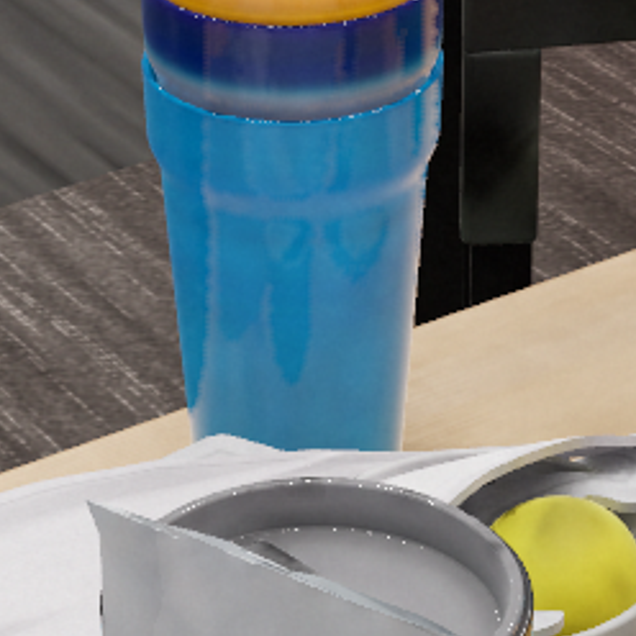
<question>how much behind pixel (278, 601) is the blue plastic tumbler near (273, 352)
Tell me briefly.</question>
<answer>The depth of the blue plastic tumbler near (273, 352) exceeds that of pixel (278, 601) by 0.442 m.</answer>
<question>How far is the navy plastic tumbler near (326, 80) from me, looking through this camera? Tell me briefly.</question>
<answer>The camera is separated from the navy plastic tumbler near (326, 80) by 0.921 m.</answer>
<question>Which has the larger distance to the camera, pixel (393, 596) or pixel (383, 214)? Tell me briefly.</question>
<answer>Ranking pixel (393, 596) and pixel (383, 214) by depth, the farther comes out as pixel (383, 214).</answer>
